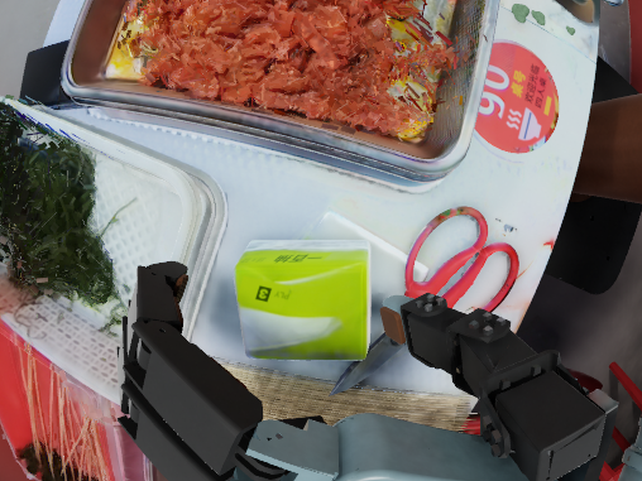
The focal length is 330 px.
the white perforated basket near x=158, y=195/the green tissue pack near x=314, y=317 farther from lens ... The white perforated basket.
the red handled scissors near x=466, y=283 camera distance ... 10.2 inches.
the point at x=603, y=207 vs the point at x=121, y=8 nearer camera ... The point at x=121, y=8.
